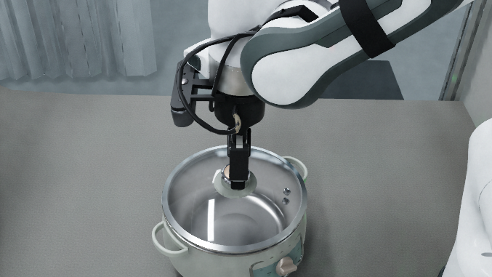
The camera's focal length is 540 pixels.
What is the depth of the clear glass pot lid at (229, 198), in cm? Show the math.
Real size: about 24.4 cm
Opposite edges: (161, 198), (307, 198)
Apparent size = 307 - 161 = 146 px
Depth = focal length * real size / apparent size = 540 * 24.4 / 146 = 90.2 cm
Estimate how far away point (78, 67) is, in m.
2.537
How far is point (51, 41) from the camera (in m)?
2.456
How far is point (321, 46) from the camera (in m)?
0.556
